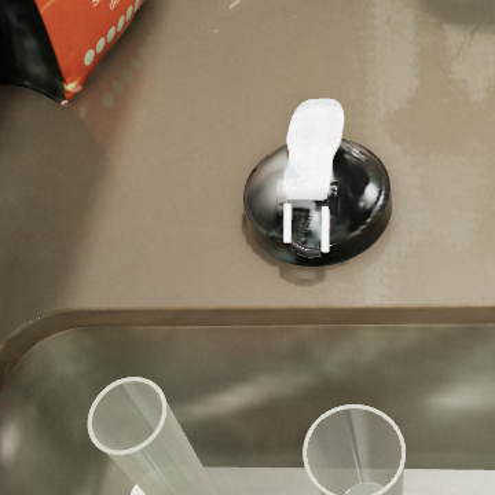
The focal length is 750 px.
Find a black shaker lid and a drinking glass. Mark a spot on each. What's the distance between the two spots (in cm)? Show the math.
Black shaker lid: pixel (349, 193), depth ≈ 45.4 cm
Drinking glass: pixel (340, 461), depth ≈ 56.6 cm
Offset in the image plane ≈ 19.5 cm
Depth offset = 56.6 − 45.4 = 11.2 cm
Total distance = √(offset in the image plane² + depth offset²) = √(19.5² + 11.2²) = 22.5 cm
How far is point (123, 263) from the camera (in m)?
0.482
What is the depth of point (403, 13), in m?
0.616
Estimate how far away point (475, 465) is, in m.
0.601
